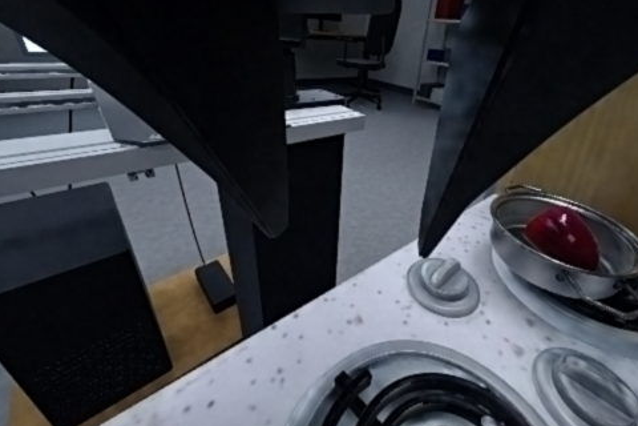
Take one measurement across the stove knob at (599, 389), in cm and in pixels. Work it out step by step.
Real size: about 2.8 cm
Endpoints: (575, 414), (614, 375)
Size in pixels = sqrt((614 - 575)^2 + (414 - 375)^2) = 55 px
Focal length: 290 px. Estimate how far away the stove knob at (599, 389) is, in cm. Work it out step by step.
Depth = focal length * real size / size in pixels = 290 * 2.8 / 55 = 14.8 cm
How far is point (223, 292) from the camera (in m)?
0.679
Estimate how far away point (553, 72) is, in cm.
3.7
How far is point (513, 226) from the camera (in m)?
0.258
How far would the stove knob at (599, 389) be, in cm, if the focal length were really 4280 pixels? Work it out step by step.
Depth = focal length * real size / size in pixels = 4280 * 2.8 / 55 = 217.9 cm
